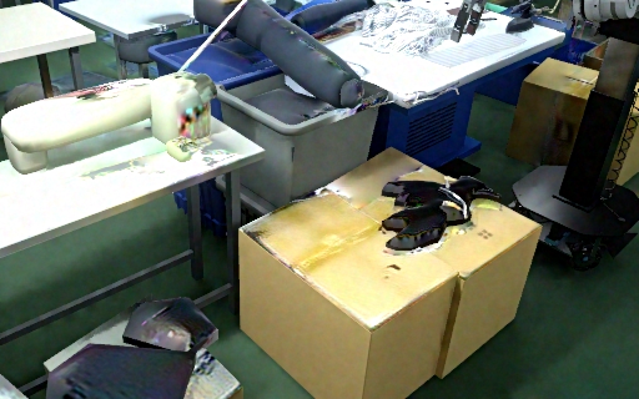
So which is further, the carton located at (387, 311) or the white striped fabric strip located at (451, 59)? Return JSON.
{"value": "white striped fabric strip"}

What distance is there between the grey fabric roll located at (298, 65) and the white striped fabric strip located at (451, 59)? Answer in cm. Return JSON.
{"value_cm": 80}

What distance is the cardboard box located at (498, 238) from the camera at? Answer in cm. Return JSON.
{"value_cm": 227}

Checking: how far is the carton located at (387, 311) from the cardboard box located at (498, 238)? Answer in cm. Return JSON.
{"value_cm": 59}

Give me the range from the camera to the grey fabric roll located at (298, 65). Answer in cm. Return JSON.
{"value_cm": 237}

Quick sanity check: the point at (448, 59) more than 200 centimetres out from the camera? Return JSON.
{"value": true}

How far does the point at (506, 377) lie from the point of view of this shot? Answer in cm. Return JSON.
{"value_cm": 235}

